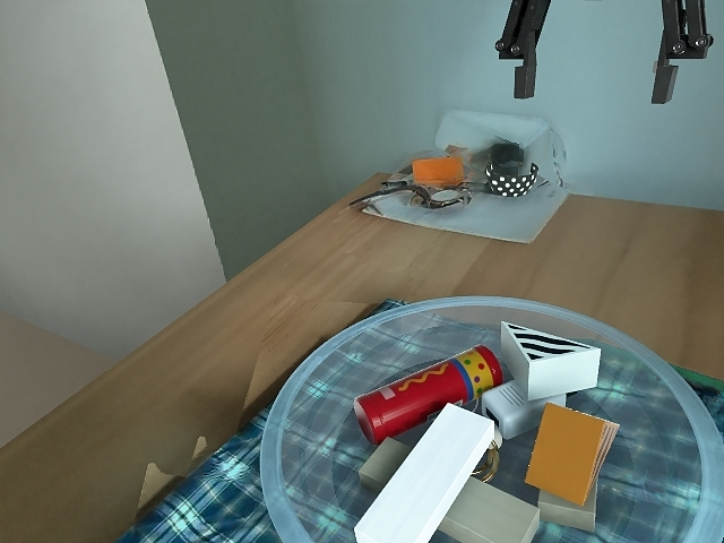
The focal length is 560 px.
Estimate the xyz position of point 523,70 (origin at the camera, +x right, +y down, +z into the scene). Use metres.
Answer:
(0.098, -0.122, 0.342)

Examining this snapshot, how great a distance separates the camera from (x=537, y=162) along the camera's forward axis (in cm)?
62.9

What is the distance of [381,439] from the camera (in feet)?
1.035

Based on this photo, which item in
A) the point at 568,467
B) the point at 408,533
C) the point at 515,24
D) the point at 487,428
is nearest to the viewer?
the point at 408,533

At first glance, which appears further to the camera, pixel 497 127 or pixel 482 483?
pixel 497 127

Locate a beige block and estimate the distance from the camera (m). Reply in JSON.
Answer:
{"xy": [571, 510], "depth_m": 0.263}

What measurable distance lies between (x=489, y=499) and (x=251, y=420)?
159 millimetres

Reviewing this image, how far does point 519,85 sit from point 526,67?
0.036 ft

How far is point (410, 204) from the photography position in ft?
1.987

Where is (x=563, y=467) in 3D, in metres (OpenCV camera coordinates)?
(0.098, 0.095, 0.272)

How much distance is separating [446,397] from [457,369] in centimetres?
1.9

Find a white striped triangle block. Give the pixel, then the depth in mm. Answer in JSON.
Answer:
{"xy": [528, 356], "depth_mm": 308}

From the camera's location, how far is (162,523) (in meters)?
0.303

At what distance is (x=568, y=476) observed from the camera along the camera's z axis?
0.884 feet

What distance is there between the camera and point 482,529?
26.1cm

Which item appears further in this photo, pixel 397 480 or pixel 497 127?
pixel 497 127

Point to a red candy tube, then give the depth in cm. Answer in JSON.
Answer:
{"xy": [428, 395], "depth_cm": 32.3}

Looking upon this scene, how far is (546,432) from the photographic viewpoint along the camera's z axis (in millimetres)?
280

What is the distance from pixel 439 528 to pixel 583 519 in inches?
2.67

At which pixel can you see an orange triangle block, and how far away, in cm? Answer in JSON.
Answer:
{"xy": [563, 466], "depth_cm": 27.2}

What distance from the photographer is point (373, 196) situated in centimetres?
61.9
